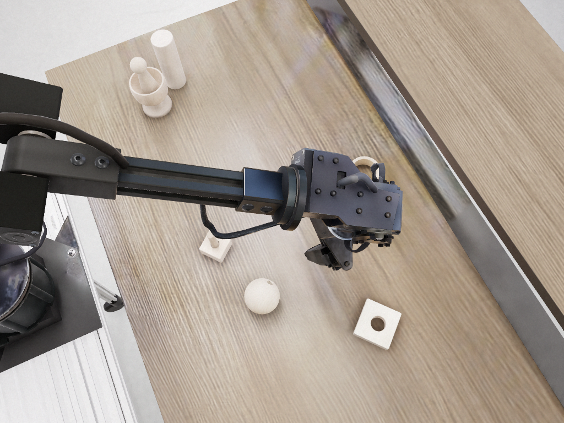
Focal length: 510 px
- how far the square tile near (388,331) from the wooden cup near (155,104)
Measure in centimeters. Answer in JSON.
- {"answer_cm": 41.5}
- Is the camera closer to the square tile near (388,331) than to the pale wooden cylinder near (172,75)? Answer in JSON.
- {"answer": true}
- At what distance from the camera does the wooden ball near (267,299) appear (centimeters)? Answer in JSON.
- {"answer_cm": 56.6}
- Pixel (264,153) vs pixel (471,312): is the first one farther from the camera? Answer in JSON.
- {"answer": true}
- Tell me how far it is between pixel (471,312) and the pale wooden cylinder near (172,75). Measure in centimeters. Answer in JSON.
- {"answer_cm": 49.2}
